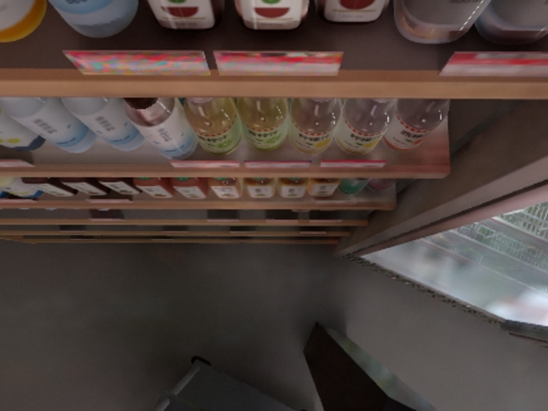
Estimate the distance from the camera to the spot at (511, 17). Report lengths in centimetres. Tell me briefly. Its depth is about 33.0 cm.
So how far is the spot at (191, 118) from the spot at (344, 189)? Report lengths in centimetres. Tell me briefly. Approximately 45.5 cm.
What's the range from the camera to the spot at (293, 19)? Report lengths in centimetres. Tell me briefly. The spot at (293, 19) sits about 34.9 cm away.
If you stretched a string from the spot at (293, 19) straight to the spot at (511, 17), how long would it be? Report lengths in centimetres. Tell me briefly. About 15.7 cm.
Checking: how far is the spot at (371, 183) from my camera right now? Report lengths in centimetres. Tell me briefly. 93.2 cm from the camera.
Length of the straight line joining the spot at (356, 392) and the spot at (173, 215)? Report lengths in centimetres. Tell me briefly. roughly 68.0 cm
